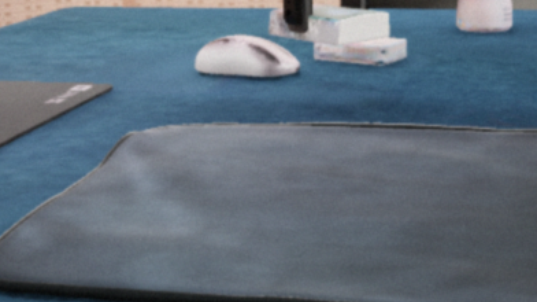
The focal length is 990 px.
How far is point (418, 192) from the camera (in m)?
0.525
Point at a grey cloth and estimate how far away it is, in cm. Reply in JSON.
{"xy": [254, 199], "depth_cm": 52.0}
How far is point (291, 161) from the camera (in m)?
0.594
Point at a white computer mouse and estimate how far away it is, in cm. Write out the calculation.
Location: (230, 61)
Endpoints: (197, 56), (293, 56)
Size in pixels = 293 - 197 = 96 px
Actual size ~ 8.8 cm
Depth = focal length * actual size / size in pixels = 990 * 8.8 / 96 = 90.8 cm
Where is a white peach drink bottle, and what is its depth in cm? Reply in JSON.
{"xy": [493, 14], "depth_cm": 113.7}
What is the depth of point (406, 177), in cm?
55.5
